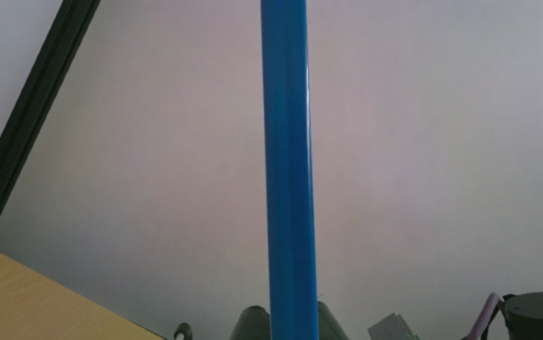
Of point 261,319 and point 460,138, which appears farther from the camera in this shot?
point 460,138

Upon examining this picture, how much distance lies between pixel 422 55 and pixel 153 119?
0.347 metres

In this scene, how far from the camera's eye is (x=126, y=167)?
63.1 cm

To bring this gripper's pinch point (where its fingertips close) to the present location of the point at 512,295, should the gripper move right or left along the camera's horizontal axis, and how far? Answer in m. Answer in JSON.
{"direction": "right", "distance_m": 0.177}

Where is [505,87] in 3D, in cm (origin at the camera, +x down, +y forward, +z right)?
(-10.2, 60.6, 29.0)

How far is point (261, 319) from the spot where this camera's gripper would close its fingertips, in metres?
0.013

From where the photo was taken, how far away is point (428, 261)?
0.625 m

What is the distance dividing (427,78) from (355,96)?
0.092 m

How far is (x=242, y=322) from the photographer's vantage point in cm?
8.5

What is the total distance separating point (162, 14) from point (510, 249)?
531mm

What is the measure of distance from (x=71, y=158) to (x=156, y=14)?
214mm

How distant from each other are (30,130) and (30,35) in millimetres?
117

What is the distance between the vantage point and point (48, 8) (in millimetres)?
572

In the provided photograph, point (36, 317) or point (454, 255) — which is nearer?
point (36, 317)

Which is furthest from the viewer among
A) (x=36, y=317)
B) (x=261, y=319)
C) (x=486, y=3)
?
(x=486, y=3)

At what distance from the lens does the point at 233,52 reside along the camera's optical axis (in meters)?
0.616

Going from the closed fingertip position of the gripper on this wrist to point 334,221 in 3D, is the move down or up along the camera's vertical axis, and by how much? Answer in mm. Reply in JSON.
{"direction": "down", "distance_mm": 35}

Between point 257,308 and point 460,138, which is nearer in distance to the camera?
point 257,308

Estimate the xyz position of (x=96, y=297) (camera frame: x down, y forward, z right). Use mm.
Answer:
(168, 645, -232)

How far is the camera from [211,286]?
0.638 meters

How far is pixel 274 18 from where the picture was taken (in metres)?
0.057

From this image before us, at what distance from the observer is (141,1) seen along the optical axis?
0.616m

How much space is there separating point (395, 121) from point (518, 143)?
15.5 cm

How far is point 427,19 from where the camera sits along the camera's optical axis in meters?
0.604

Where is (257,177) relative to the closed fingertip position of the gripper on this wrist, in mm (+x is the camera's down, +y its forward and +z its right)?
(-22, 530, -20)

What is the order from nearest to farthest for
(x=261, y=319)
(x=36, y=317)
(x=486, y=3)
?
(x=261, y=319) → (x=36, y=317) → (x=486, y=3)

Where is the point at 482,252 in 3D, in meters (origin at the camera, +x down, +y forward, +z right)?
(0.105, 0.622, 0.268)
